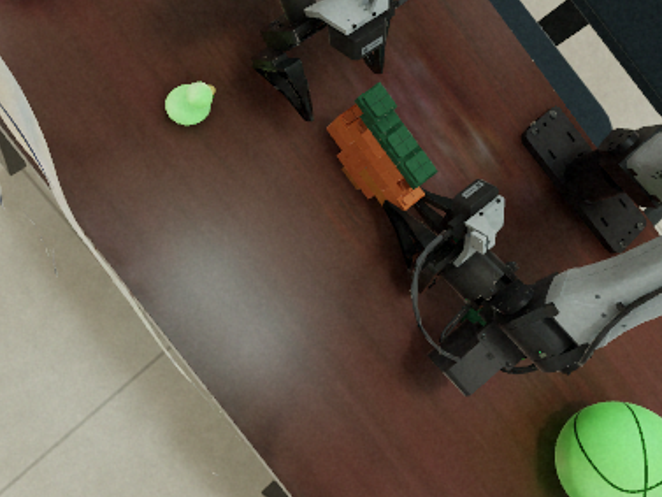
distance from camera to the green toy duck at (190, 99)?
0.720 metres
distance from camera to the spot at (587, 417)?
0.789 metres
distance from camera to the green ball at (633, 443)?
0.745 metres
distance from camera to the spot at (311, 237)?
0.786 metres
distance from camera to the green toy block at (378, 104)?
0.697 metres
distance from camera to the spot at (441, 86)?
0.880 metres
